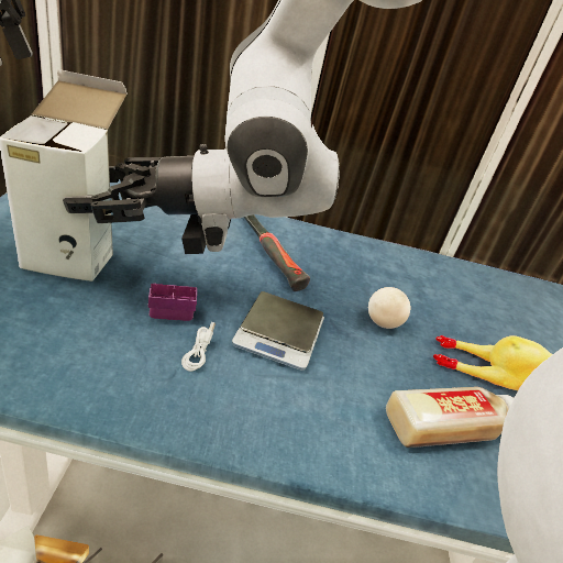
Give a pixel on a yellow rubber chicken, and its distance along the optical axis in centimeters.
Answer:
[511, 363], 65.9 centimeters

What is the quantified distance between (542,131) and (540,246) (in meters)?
0.25

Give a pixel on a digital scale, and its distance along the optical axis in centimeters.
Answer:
(269,331), 64.3 centimeters

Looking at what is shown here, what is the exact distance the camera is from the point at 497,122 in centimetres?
104.6

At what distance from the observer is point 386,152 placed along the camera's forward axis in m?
1.05

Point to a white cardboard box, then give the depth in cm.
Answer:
(72, 163), 56.3 cm

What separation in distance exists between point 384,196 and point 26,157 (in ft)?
2.54

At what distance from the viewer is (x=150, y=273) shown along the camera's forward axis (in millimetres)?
723

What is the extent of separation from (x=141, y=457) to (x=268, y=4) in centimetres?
80.3

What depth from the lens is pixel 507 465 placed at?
138mm

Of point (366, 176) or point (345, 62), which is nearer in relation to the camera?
point (345, 62)

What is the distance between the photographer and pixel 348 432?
0.55 m

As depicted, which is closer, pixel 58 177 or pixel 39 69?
pixel 58 177

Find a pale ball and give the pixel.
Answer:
(394, 305)

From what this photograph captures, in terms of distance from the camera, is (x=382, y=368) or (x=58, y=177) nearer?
(x=58, y=177)

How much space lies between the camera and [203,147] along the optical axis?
1.917 ft

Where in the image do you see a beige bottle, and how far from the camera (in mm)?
[440, 408], 555 mm

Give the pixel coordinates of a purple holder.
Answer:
(178, 309)

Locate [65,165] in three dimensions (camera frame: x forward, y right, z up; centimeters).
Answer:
(56.5, -25.8, 13.8)

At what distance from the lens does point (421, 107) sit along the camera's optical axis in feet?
3.29

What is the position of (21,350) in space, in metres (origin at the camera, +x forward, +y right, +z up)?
(0.549, -0.301, -0.080)

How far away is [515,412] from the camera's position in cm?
14.4

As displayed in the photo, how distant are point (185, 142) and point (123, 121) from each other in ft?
0.44
